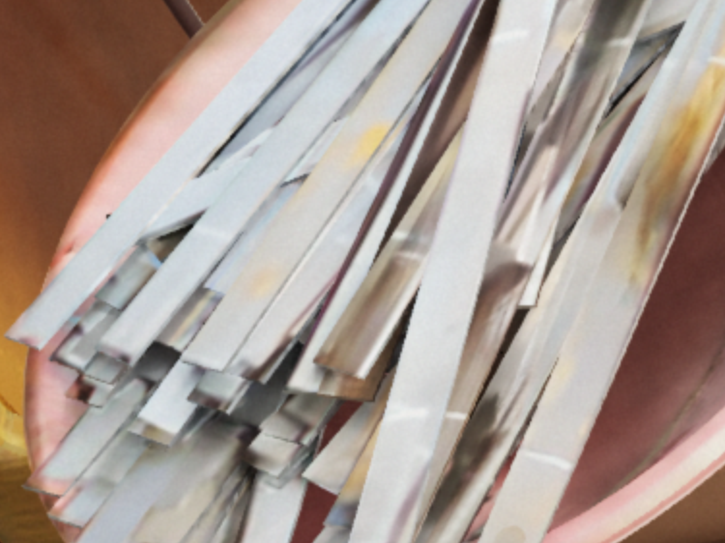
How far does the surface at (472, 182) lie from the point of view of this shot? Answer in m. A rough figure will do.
1.7 meters
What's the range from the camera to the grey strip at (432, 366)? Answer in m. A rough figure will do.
1.6 meters
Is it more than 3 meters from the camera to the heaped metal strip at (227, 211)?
no
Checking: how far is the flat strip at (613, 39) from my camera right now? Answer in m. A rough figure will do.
1.7 meters
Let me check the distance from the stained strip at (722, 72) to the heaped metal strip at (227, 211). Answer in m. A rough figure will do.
0.2 meters
